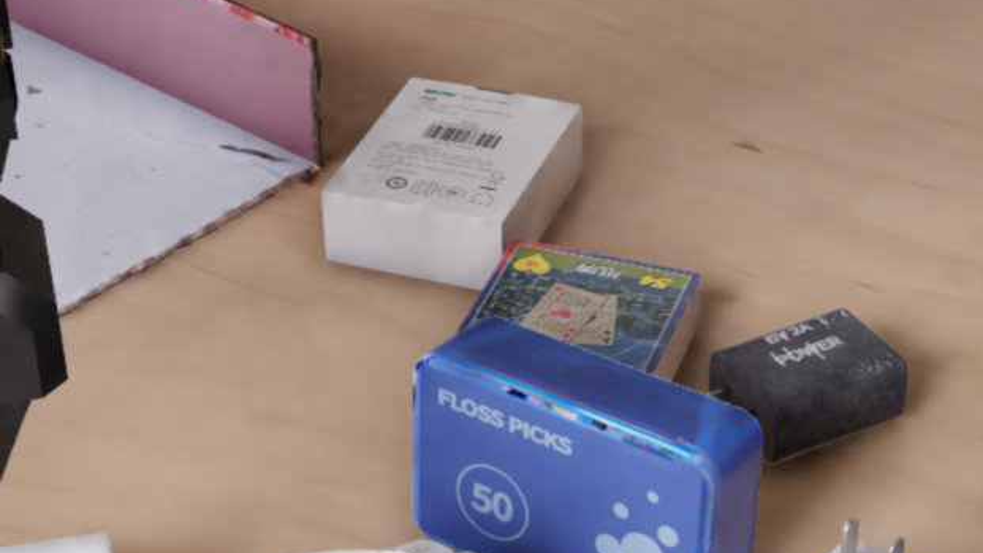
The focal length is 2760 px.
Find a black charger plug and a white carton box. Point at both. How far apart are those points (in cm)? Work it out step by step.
Black charger plug: at (785, 369), depth ~ 77.5 cm
White carton box: at (488, 192), depth ~ 84.0 cm
Gap across the image ~ 10.2 cm
Depth gap = 84.0 - 77.5 = 6.5 cm
Distance = sqrt(gap across the image**2 + depth gap**2) = sqrt(10.2**2 + 6.5**2) = 12.1 cm
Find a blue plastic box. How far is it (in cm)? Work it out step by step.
Position in the image: (504, 465)
Edge pixels: (413, 414), (755, 543)
Span in the image = sqrt((755 - 413)**2 + (543 - 414)**2) = 366 px
True span ~ 9.6 cm
Distance from the camera = focal length * true span / span in the image = 2760 * 9.6 / 366 = 72.4 cm
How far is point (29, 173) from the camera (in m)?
0.892
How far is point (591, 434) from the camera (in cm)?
69.3
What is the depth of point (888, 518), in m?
0.757
